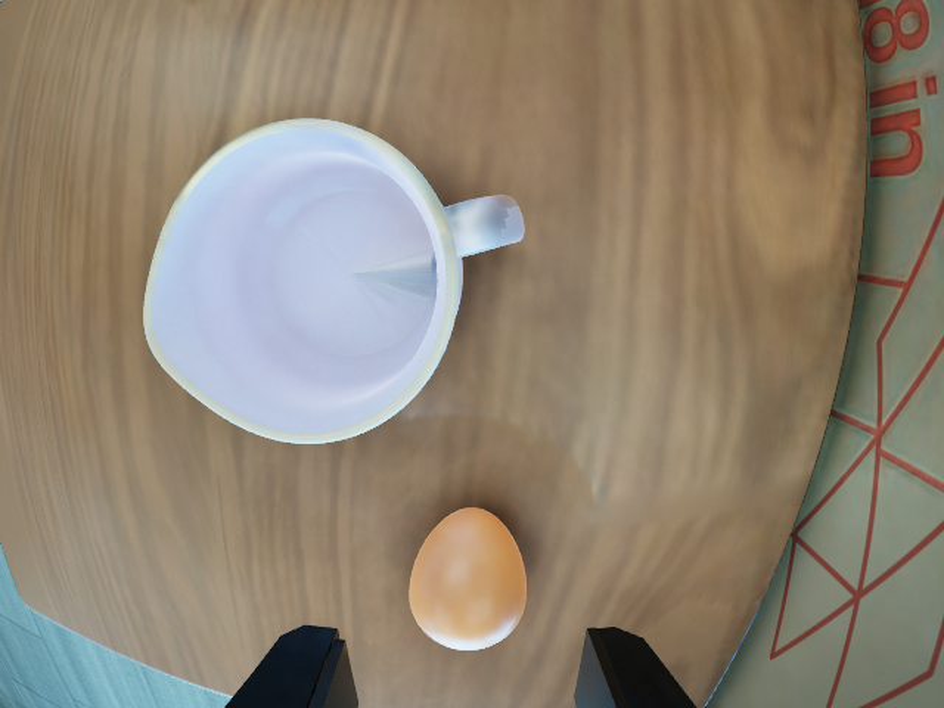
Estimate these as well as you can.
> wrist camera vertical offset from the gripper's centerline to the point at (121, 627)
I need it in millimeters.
56 mm down
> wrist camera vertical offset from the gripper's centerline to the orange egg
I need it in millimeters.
11 mm up
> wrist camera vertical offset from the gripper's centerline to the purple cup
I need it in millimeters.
95 mm up
